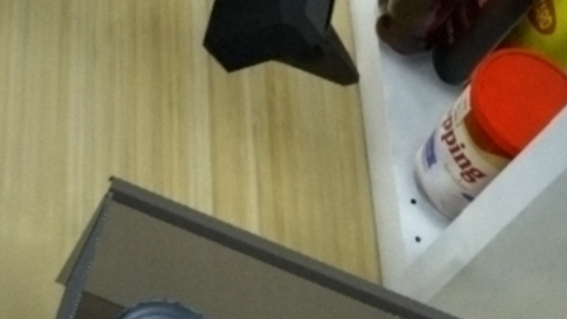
The depth of the spot at (6, 23) is 104.3 cm.
By my estimate, the spot at (431, 220) is 105.5 cm from the camera.
The distance from the camera to the spot at (425, 99) is 111.7 cm.
The camera's distance to the spot at (440, 150) comes out to 102.9 cm.
The camera sees the spot at (289, 226) at a depth of 104.8 cm.
The scene depth at the spot at (193, 195) is 102.9 cm.
Measured point to point, the spot at (6, 23) and the spot at (289, 226) are 25.1 cm apart.
